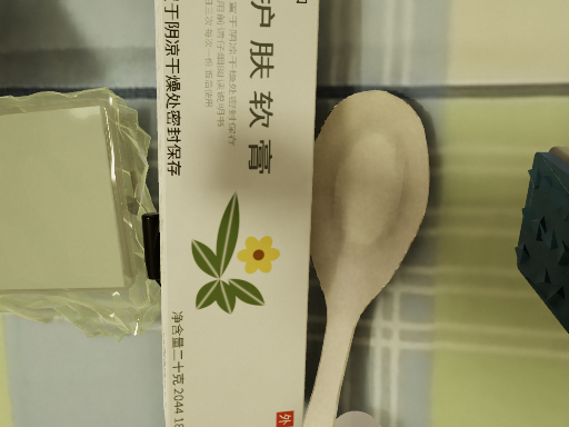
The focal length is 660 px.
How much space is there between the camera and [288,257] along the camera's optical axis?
171mm

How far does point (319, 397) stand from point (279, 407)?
0.037 ft

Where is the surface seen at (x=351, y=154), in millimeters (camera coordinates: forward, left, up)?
(187, -19, 17)

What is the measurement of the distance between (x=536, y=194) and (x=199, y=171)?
0.088 m

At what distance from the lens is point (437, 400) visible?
19.8cm

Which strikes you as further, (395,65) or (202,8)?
(395,65)

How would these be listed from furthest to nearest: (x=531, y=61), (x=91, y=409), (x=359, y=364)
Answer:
1. (x=91, y=409)
2. (x=359, y=364)
3. (x=531, y=61)

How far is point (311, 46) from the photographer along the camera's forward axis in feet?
0.519

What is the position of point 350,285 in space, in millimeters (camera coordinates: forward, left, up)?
(189, -19, -21)

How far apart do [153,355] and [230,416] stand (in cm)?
4.9

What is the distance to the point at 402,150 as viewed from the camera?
0.182 metres

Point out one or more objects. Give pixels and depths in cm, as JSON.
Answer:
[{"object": "white spoon", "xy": [356, 171], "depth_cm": 18.7}]

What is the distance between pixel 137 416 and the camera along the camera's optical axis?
0.733ft

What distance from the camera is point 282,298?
6.83 inches

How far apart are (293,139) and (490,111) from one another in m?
0.057

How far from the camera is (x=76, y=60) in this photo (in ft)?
0.669

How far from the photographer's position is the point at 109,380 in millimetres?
224

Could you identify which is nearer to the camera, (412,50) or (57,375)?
(412,50)
